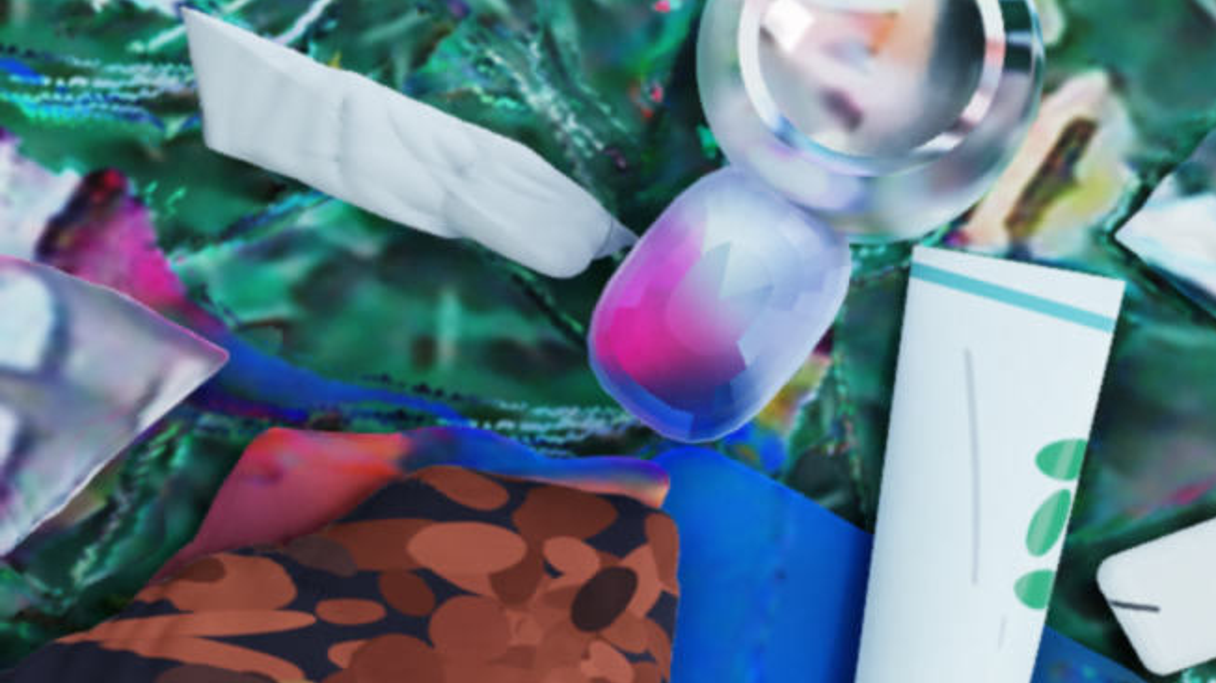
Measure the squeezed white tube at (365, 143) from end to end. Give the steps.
True size ≈ 7.6 cm
Edges: (195, 76), (604, 238)
Apparent size = √((604 − 195)² + (238 − 76)²) = 440 px
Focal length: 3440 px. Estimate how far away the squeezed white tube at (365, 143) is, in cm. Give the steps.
Depth = focal length × true size / apparent size = 3440 × 7.6 / 440 = 59.4 cm
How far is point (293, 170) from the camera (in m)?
0.59
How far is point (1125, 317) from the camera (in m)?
0.64
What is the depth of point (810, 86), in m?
0.58
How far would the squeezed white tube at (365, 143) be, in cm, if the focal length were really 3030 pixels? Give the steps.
Depth = focal length × true size / apparent size = 3030 × 7.6 / 440 = 52.3 cm
